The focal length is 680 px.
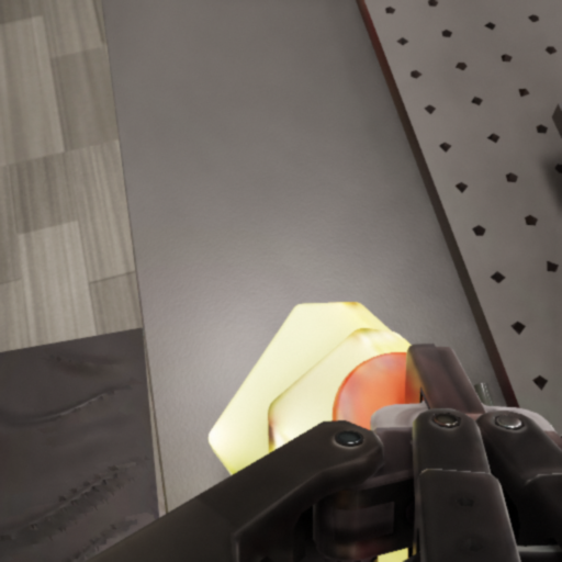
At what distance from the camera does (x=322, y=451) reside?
11.4 centimetres

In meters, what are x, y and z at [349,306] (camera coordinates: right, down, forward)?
(0.025, 0.009, 0.246)

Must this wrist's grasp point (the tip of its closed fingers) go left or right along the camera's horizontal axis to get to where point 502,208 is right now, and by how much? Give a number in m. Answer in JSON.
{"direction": "right", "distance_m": 0.069}

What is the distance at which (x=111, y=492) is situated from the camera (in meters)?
1.14

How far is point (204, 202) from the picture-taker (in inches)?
13.65

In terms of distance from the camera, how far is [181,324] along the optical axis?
31.5cm

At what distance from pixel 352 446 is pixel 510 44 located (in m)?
0.32

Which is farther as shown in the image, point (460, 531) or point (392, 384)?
point (392, 384)

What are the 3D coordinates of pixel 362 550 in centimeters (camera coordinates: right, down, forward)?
(1.4, 4.7, 11.8)

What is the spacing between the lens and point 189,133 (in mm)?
368

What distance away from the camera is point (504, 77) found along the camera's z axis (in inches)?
14.19

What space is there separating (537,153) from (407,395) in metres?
0.22

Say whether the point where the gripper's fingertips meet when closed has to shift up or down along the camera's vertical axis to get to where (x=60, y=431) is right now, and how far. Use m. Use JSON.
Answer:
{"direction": "down", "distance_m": 0.234}

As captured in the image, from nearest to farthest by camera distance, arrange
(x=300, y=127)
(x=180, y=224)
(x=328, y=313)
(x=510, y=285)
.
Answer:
(x=328, y=313) < (x=510, y=285) < (x=180, y=224) < (x=300, y=127)

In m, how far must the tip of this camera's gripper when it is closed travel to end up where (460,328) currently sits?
0.15

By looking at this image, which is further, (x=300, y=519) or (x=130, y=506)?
(x=130, y=506)

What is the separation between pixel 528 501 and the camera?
4.01 inches

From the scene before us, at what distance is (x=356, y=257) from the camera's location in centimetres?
32.8

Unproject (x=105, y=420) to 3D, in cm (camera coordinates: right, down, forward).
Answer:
(-30.7, 24.5, 118.3)

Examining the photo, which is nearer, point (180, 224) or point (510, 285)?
point (510, 285)

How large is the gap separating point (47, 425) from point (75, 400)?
2.81 inches

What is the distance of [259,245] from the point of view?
334 mm

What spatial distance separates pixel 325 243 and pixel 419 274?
4.8 centimetres

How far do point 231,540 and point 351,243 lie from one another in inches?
9.82

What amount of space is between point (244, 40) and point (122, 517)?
3.040ft

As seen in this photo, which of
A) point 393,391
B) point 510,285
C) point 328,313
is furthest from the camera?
point 510,285

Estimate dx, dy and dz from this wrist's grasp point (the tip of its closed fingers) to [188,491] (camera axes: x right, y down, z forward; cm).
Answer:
(-7.5, 6.2, 11.0)
